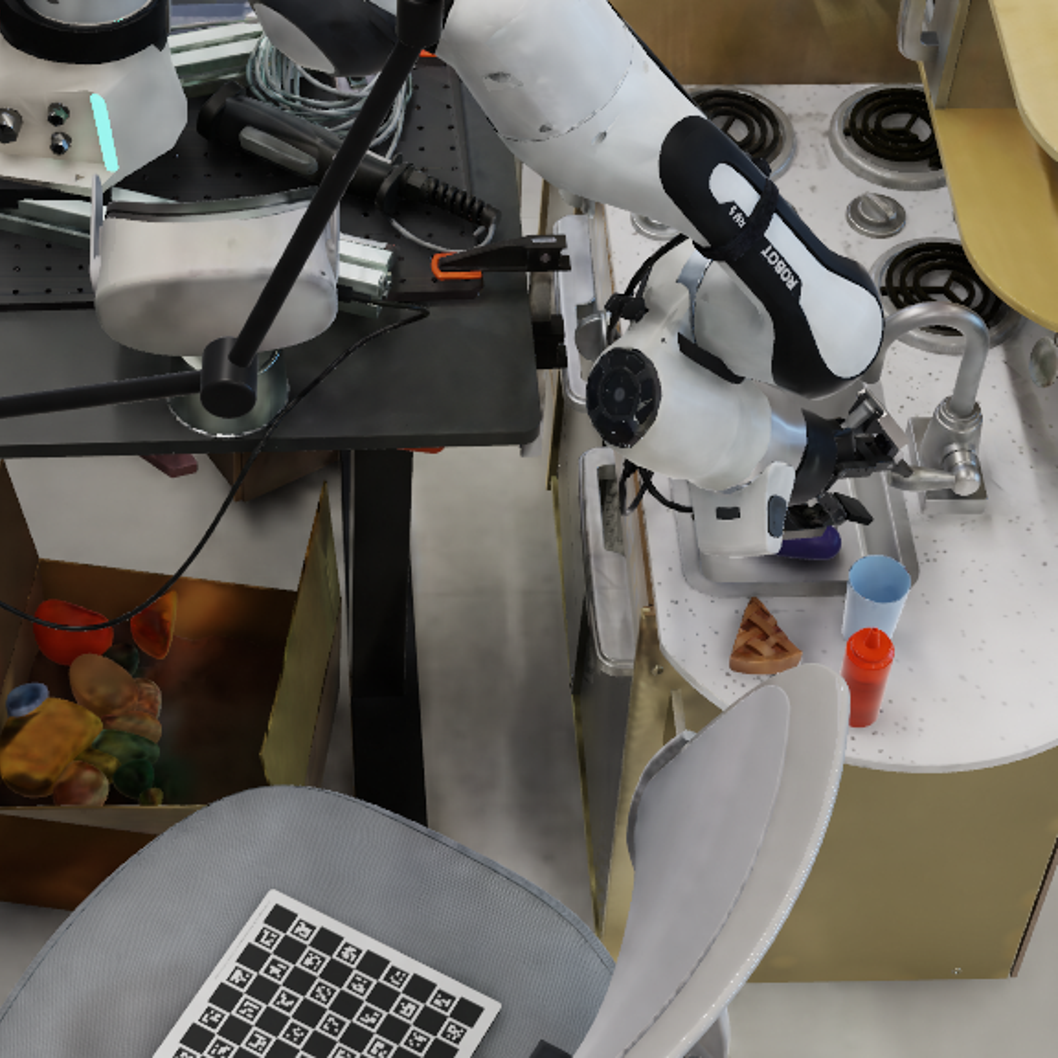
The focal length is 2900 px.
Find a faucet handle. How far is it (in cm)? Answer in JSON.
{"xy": [924, 478], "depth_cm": 228.5}
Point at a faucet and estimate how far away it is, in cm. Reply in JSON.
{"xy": [904, 318], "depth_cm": 221.3}
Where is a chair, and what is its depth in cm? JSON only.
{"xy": [114, 972], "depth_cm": 217.2}
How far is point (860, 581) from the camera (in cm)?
223.4
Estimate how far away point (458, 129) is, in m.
2.390
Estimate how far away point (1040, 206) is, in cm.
221.0
